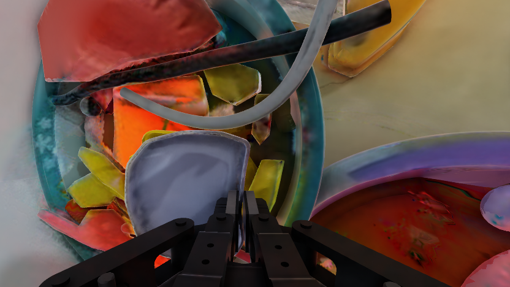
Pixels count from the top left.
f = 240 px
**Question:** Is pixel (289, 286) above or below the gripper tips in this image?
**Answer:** below

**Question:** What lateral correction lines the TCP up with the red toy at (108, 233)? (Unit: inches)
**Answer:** 6.5 in left

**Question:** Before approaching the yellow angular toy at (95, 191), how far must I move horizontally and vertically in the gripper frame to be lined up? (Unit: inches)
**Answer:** 7.0 in left; 1.6 in down

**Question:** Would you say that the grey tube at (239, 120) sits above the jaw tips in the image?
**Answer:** yes

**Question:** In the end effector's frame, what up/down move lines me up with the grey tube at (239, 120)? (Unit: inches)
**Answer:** 2.1 in up

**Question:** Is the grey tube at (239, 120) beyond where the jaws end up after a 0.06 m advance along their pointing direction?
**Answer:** no

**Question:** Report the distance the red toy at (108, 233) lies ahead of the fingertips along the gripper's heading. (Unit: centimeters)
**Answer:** 12.1 cm

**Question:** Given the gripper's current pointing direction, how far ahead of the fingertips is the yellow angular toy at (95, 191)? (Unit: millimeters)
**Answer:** 129 mm

